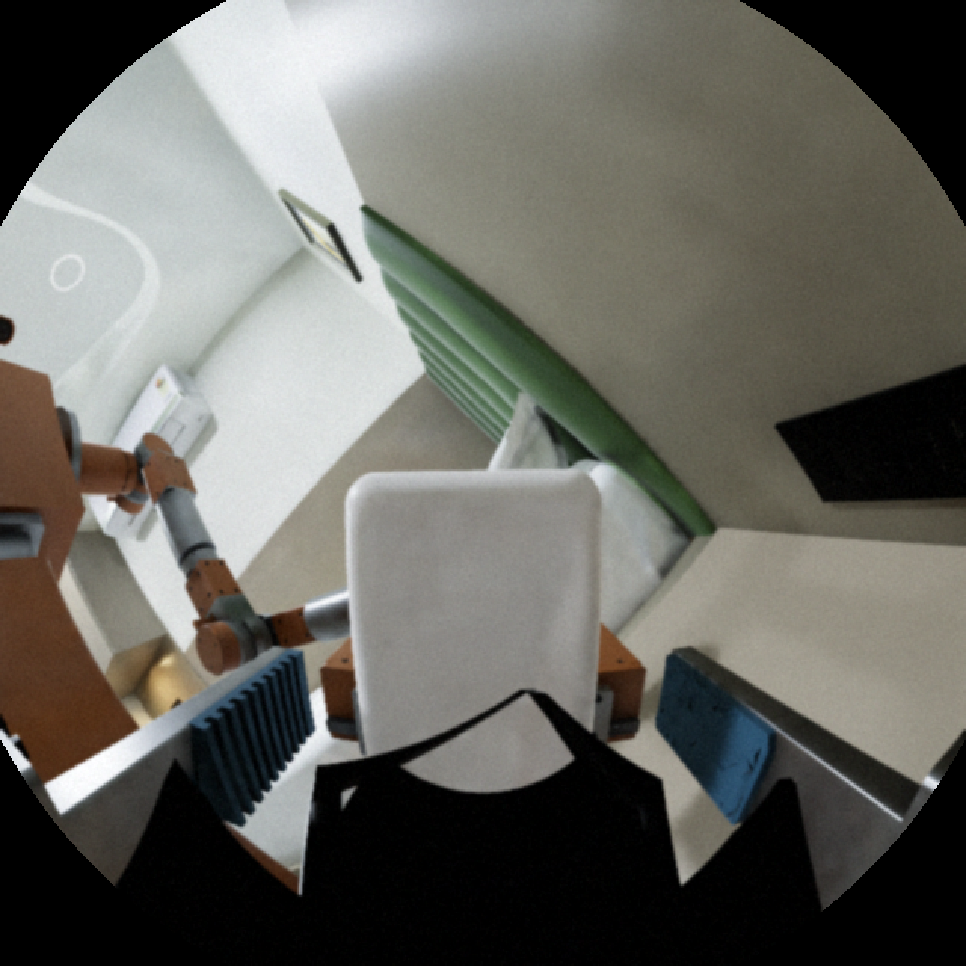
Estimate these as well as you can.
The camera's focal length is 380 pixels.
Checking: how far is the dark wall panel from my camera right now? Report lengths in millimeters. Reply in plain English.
By my estimate, the dark wall panel is 137 millimetres from the camera.
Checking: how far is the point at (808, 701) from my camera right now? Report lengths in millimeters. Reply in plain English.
By my estimate, the point at (808, 701) is 179 millimetres from the camera.
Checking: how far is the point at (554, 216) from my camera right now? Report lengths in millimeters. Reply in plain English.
By my estimate, the point at (554, 216) is 283 millimetres from the camera.
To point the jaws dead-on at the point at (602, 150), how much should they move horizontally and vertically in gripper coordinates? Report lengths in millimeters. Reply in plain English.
To line the gripper up with the point at (602, 150) in its own frame, it should move 84 millimetres right and 290 millimetres up.
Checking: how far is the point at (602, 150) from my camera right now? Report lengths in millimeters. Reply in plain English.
By my estimate, the point at (602, 150) is 181 millimetres from the camera.
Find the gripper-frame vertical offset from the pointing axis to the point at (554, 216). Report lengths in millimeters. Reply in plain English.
The up/down move of the end effector in its own frame that lines it up with the point at (554, 216) is 308 millimetres up.
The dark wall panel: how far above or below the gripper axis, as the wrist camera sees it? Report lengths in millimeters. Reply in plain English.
Viewed through the wrist-mounted camera, the dark wall panel is displaced vertically from the gripper's boresight by 94 millimetres up.
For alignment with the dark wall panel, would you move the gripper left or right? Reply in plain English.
Compared with the jaws, the dark wall panel is off to the right.
